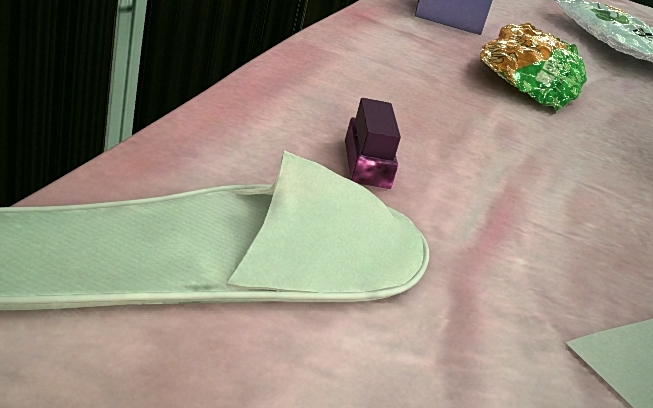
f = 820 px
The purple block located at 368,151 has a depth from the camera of 56.6 centimeters.
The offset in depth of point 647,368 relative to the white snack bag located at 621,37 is -47.3 centimeters.
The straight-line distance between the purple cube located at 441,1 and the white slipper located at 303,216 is 52.7 centimeters.
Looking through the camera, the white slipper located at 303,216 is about 47.1 centimeters away.
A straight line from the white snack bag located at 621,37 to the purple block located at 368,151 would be 50.5 centimeters long.
